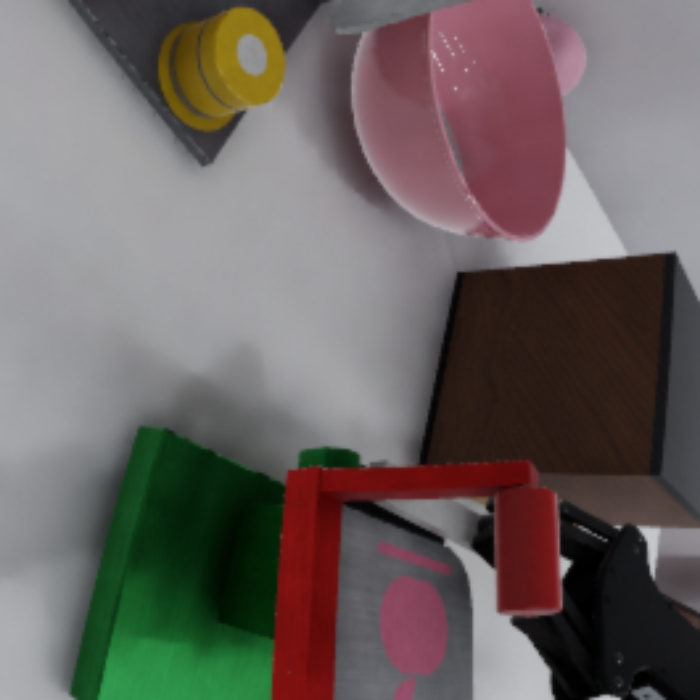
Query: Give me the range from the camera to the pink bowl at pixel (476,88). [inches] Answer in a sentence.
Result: In this image, the depth of the pink bowl at pixel (476,88) is roughly 16.4 inches.
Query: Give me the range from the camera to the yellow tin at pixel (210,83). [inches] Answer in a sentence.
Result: In this image, the depth of the yellow tin at pixel (210,83) is roughly 10.1 inches.
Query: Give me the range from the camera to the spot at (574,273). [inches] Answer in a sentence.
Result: In this image, the depth of the spot at (574,273) is roughly 15.5 inches.
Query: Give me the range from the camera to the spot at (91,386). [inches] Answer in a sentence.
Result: In this image, the depth of the spot at (91,386) is roughly 9.9 inches.
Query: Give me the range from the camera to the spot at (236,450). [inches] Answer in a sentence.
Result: In this image, the depth of the spot at (236,450) is roughly 12.0 inches.
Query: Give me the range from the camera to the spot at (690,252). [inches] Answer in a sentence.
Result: In this image, the depth of the spot at (690,252) is roughly 27.3 inches.
